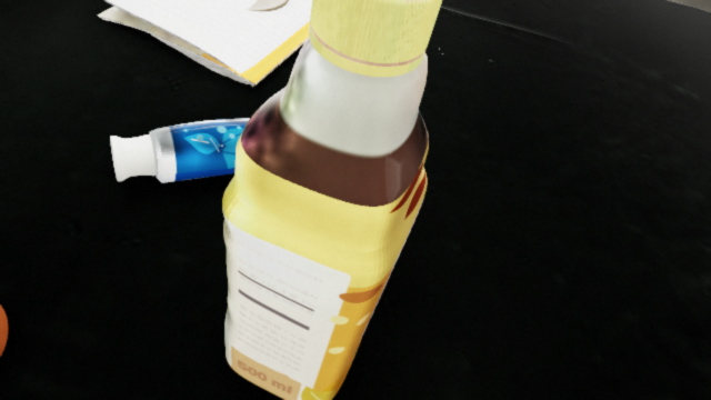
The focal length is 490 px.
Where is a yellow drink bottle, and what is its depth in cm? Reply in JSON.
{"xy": [322, 187], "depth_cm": 13.0}
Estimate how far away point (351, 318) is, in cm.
16.6
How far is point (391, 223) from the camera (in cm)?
14.0
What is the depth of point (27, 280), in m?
0.251
